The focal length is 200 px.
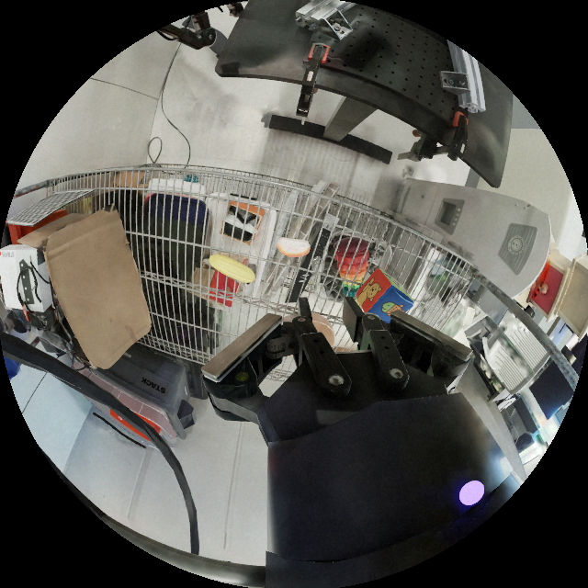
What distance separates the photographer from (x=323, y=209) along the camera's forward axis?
0.83 m

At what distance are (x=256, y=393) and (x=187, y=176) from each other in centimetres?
118.5

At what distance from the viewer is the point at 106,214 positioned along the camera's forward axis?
287 millimetres

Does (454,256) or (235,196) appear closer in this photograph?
(454,256)

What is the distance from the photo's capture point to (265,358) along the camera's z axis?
4.83 inches

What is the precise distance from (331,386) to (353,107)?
622mm

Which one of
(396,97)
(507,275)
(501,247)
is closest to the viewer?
(396,97)

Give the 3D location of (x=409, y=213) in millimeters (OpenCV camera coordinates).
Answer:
(547, -381, 814)

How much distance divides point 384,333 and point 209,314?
99.6 cm

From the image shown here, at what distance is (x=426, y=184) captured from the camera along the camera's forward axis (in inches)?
27.14

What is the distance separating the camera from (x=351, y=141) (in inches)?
30.85

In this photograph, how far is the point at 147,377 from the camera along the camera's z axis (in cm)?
58.0

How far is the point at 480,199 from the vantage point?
0.41 meters

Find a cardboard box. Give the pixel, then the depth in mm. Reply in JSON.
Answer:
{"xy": [115, 311], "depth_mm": 362}

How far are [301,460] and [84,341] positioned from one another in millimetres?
537

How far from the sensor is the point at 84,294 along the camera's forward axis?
268 mm

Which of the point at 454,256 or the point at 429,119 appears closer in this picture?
the point at 429,119

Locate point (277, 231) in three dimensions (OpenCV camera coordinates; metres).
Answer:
(-0.073, -0.280, 0.896)
